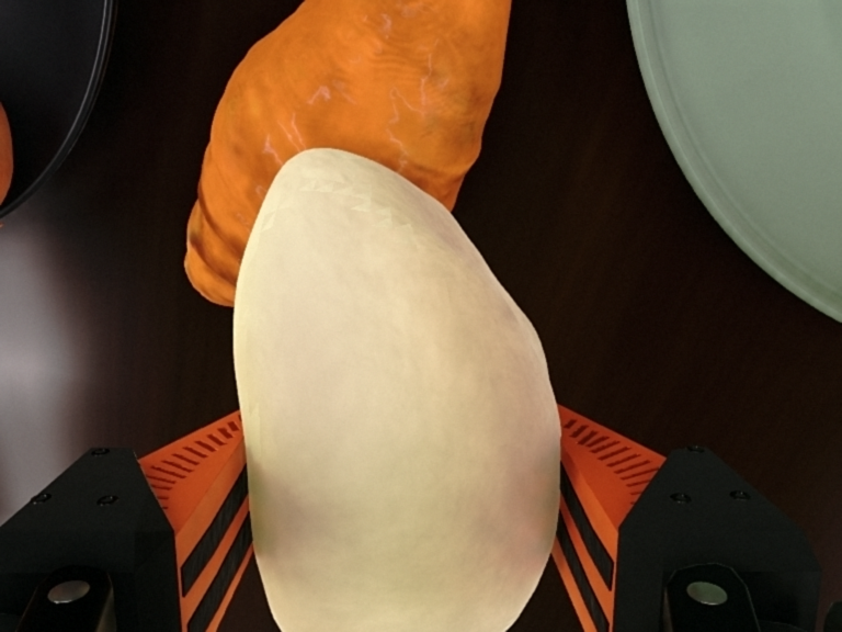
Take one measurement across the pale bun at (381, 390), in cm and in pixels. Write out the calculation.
Actual span ≈ 5.7 cm
Endpoints: (238, 390), (552, 390)
Span in the image = 552 - 238 = 314 px
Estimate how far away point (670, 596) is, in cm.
9.2
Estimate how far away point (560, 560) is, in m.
0.146
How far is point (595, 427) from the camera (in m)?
0.152
